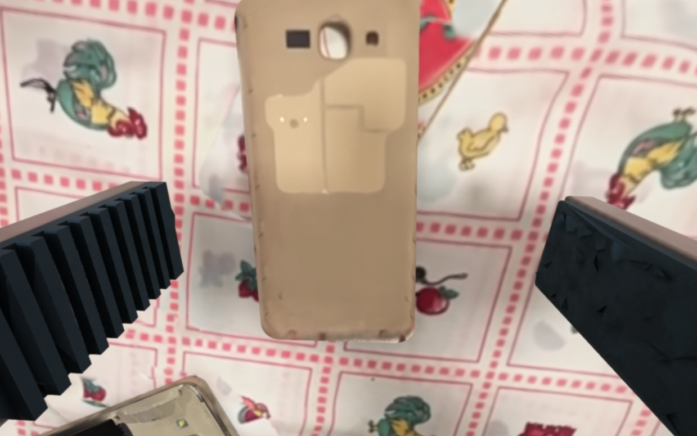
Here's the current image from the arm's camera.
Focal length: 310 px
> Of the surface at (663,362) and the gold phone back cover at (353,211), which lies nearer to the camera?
The surface at (663,362)
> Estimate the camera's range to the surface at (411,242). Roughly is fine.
About 15 cm
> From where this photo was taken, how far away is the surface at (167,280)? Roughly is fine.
About 7 cm
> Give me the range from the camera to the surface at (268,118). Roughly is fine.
About 14 cm
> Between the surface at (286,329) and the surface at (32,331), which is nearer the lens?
The surface at (32,331)
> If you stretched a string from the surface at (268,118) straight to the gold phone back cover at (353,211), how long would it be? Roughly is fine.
About 6 cm
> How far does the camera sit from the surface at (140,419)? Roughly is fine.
About 17 cm
